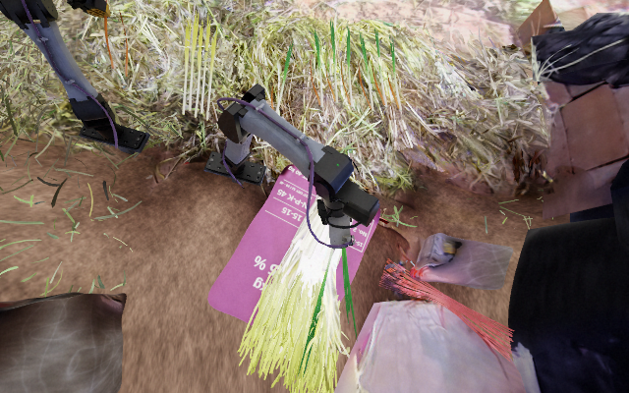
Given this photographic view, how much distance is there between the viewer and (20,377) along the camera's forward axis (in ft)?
2.006

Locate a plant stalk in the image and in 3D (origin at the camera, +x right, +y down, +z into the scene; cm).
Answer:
(194,43), at (-51.9, -65.9, 108.2)

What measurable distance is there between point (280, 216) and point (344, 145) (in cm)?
47.0

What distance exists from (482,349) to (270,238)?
89.5cm

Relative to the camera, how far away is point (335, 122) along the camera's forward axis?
104.8 centimetres

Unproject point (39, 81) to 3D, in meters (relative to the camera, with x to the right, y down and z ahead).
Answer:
(-1.013, -0.426, 0.925)

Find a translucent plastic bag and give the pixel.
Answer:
(445, 267)

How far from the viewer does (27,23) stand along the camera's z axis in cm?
63.6

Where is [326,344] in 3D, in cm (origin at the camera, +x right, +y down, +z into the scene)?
(3.4, 40.5, 68.6)

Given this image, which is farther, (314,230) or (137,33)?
(137,33)

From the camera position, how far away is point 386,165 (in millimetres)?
1118

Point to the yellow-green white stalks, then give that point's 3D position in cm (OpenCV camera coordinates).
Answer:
(294, 308), at (-5.5, 30.3, 68.2)

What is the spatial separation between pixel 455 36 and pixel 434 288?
4.852 ft

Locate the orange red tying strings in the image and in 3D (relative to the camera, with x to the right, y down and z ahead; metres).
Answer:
(396,270), at (0.324, 0.293, 0.990)

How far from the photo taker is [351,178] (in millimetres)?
1099

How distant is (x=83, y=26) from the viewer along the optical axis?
933 millimetres

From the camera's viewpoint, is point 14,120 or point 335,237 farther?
point 14,120

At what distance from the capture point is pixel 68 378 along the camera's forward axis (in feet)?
2.049

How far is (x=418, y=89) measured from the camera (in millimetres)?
1114

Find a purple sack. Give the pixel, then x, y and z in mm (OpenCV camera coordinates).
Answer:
(238, 297), at (-224, 296, 736)

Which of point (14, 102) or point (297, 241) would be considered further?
point (14, 102)

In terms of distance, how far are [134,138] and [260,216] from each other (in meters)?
0.546
